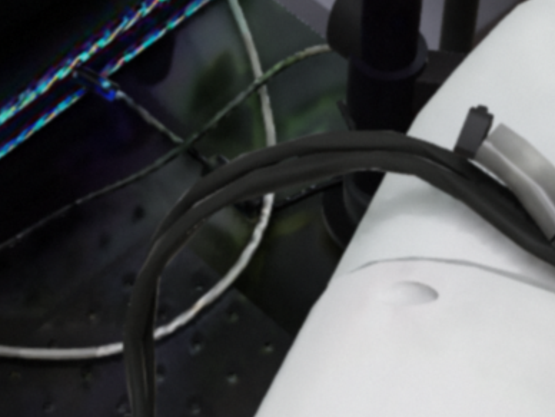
sensor-to-spot at 416,106 distance: 0.893 m.
the spot at 170,62 depth from viewpoint: 1.049 m.
the spot at 371,195 depth from viewpoint: 0.952 m.
measured distance the spot at 66,111 to the spot at 286,290: 0.170 m.
the spot at 50,310 distance to camera: 0.951 m.
d(the spot at 371,195, the spot at 416,106): 0.075 m.
the spot at 50,310 distance from the spot at 170,62: 0.176 m.
